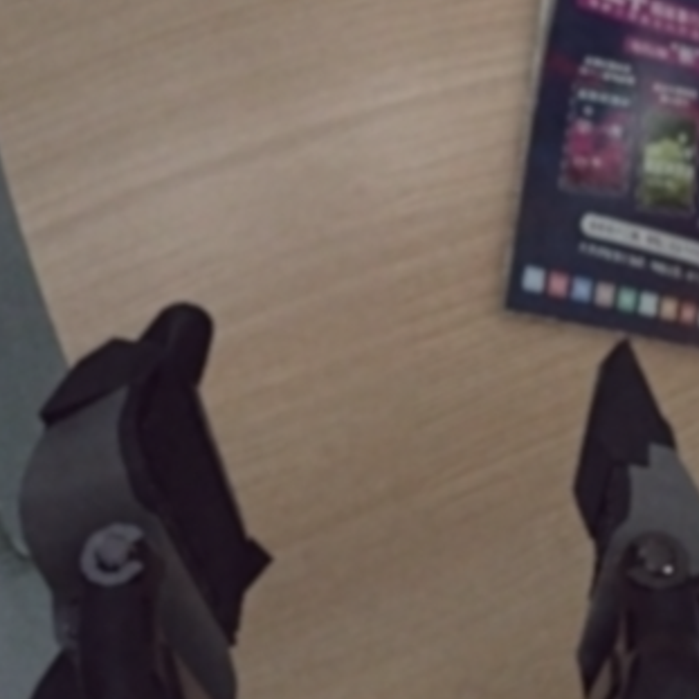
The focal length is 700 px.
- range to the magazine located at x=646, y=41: 360 millimeters
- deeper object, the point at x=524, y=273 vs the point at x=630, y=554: the point at x=524, y=273
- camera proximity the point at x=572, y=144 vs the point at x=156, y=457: the point at x=156, y=457
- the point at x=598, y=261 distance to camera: 361 millimeters
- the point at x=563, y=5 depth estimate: 341 millimeters
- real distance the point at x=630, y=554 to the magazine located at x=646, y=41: 376 millimeters
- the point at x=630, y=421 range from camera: 106 millimeters
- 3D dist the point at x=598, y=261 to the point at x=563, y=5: 146 millimeters
